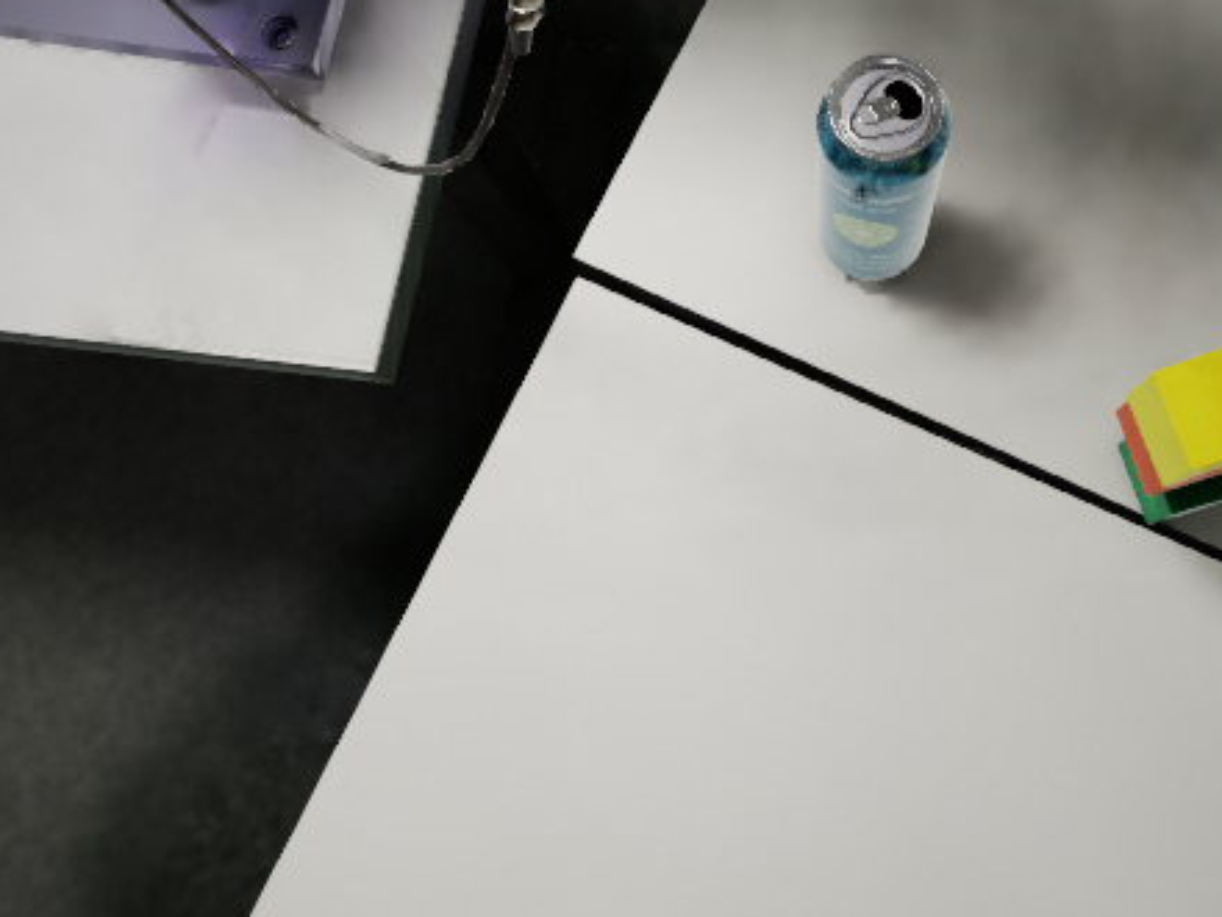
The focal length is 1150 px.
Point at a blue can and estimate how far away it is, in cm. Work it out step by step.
Pixel: (862, 140)
Edge pixels: (817, 166), (944, 166)
Size in the image = 944 - 817 = 127 px
Physical size ≈ 6.3 cm
Distance = focal length · physical size / size in the image = 1150 · 6.3 / 127 = 57.0 cm
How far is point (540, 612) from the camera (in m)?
0.672
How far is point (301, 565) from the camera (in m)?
1.431
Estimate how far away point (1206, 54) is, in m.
0.718
